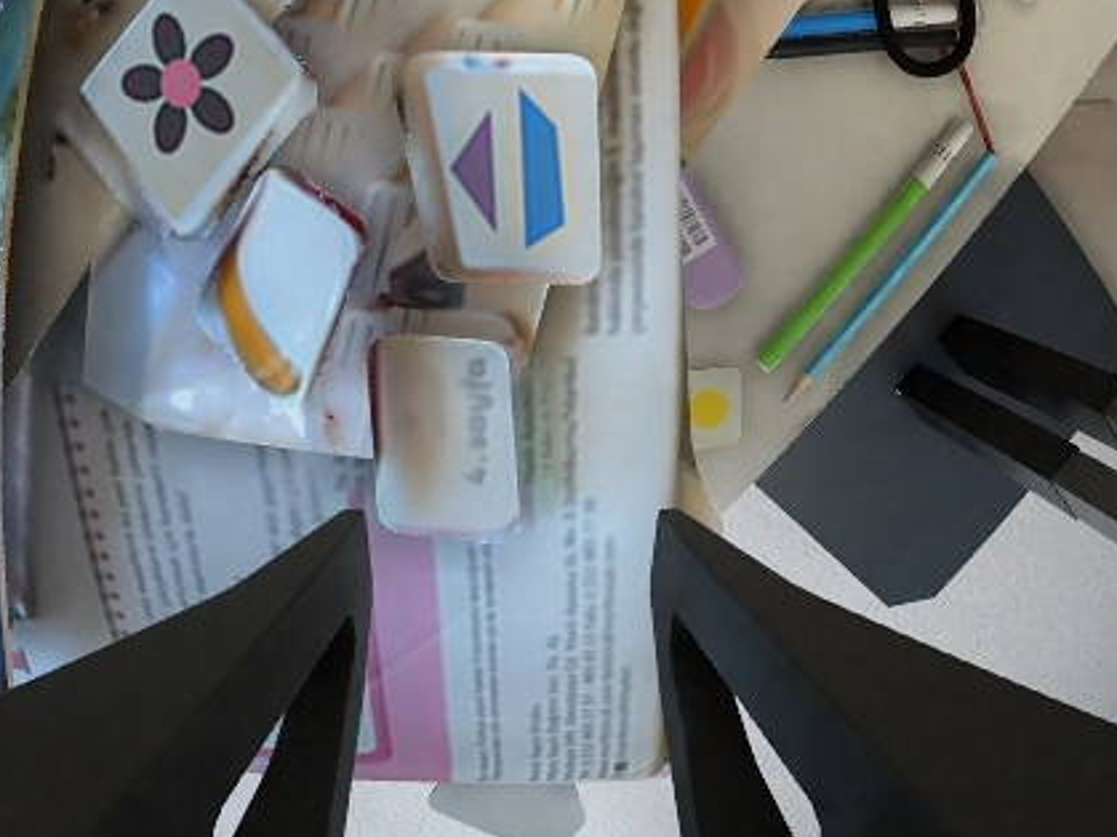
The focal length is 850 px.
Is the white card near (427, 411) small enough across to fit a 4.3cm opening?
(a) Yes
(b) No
(a) Yes
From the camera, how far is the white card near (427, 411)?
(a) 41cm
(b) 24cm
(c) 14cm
(c) 14cm
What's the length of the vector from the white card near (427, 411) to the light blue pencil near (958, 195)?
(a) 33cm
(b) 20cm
(a) 33cm
